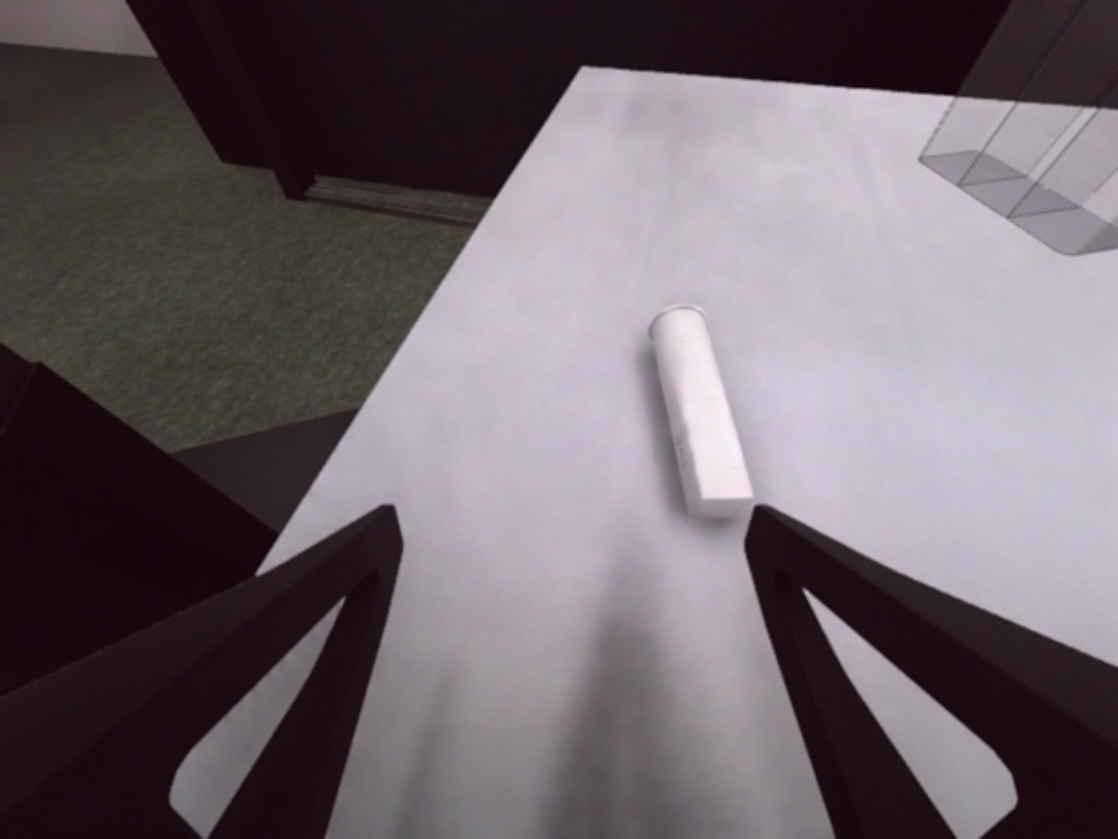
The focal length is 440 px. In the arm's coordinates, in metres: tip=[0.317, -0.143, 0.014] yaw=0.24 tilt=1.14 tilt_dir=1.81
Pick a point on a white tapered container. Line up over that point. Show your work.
White tapered container: pixel (675, 343)
Going straight down, the gripper lands at: (570, 581)
Offset right in the image ~ 0.043 m
Offset up in the image ~ 0.089 m
Image right, in the arm's axes = (cos(yaw), sin(yaw)) = (cos(0.24), sin(0.24)) = (0.971, 0.238)
Image up, in the arm's axes = (-sin(yaw), cos(yaw)) = (-0.238, 0.971)
Move = offset right * image right + offset up * image up = 0.043 * (0.971, 0.238) + 0.089 * (-0.238, 0.971) = (0.021, 0.097) m
Goal = tip + move = (0.317, -0.143) + (0.021, 0.097) = (0.338, -0.046) m
Length of the move = sqrt(0.021**2 + 0.097**2) = 0.099 m
Lined up before moving (within 0.02 m)? 0.099 >= 0.02, so no
